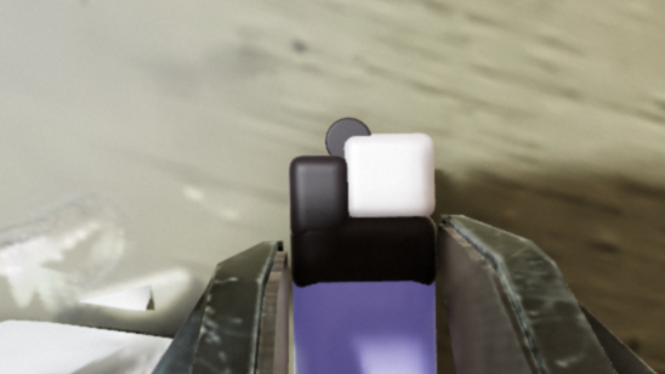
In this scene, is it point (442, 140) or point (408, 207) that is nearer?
point (408, 207)

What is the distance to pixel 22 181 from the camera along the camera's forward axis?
121mm

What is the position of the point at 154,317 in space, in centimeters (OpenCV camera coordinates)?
(-3.5, 2.6, 12.7)

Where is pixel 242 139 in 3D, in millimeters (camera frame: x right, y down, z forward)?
(-18, -10, 127)

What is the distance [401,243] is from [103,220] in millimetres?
62

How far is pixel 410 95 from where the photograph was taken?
0.434 ft

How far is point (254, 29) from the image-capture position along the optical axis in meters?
0.127

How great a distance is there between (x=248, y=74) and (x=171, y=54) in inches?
0.61

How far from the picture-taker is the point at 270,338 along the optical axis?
6.7 cm

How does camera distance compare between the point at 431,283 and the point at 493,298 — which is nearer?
the point at 493,298

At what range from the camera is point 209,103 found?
0.126 meters

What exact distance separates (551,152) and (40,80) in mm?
106

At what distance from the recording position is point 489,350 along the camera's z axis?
7.4cm

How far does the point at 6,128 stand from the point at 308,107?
0.193ft

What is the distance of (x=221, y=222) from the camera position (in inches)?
5.03

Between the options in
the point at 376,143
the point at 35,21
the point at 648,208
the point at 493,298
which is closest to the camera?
the point at 493,298

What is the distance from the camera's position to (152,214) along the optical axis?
0.125m
